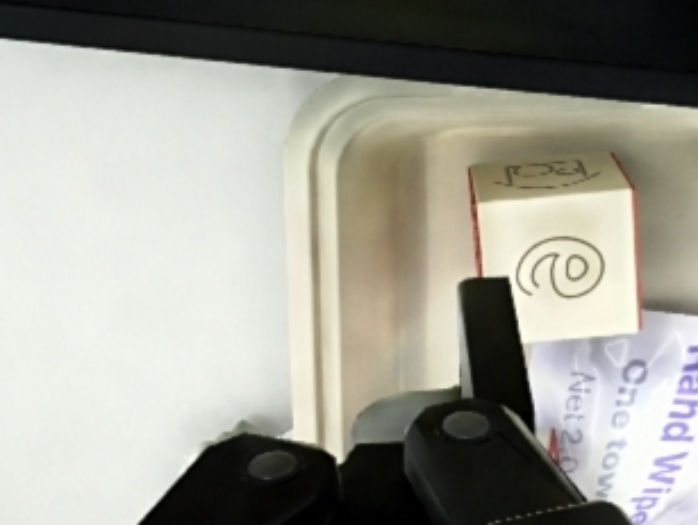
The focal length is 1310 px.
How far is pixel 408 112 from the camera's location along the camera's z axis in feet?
0.787

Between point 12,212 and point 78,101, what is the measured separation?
29mm

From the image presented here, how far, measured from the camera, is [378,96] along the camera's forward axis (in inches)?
9.26

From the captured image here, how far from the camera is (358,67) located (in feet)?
0.701

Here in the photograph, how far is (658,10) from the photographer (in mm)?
240

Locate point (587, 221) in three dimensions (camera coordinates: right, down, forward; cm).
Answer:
(4.4, -0.8, 24.2)

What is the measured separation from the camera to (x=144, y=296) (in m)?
0.286

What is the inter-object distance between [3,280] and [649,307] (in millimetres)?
139

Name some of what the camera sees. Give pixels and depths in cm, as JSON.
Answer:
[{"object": "block", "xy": [583, 219], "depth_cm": 24.2}]

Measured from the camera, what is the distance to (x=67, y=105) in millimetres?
272

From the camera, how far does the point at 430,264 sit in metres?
0.279

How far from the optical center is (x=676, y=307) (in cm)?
27.9

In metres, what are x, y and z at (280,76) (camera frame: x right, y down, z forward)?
(-0.014, -0.038, 0.268)
